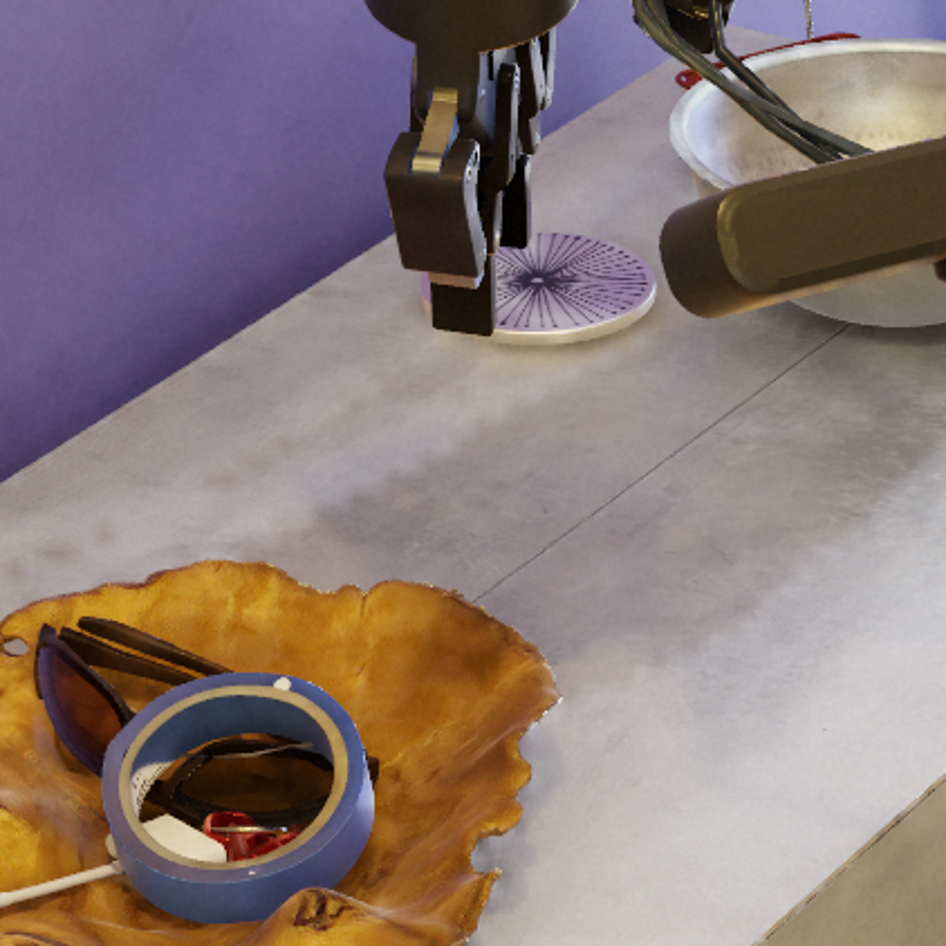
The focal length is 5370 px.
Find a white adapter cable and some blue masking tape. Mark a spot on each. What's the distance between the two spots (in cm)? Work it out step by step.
White adapter cable: pixel (99, 873), depth ≈ 189.3 cm
Blue masking tape: pixel (283, 707), depth ≈ 191.2 cm
Difference across the image ≈ 8.6 cm
Depth difference = 191.2 - 189.3 = 1.9 cm
Total distance = √(difference across the image² + depth difference²) = √(8.6² + 1.9²) = 8.8 cm
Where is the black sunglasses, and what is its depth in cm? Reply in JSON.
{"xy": [68, 700], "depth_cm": 194.3}
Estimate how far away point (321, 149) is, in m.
2.411
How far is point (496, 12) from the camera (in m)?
1.750
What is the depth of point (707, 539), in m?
2.156
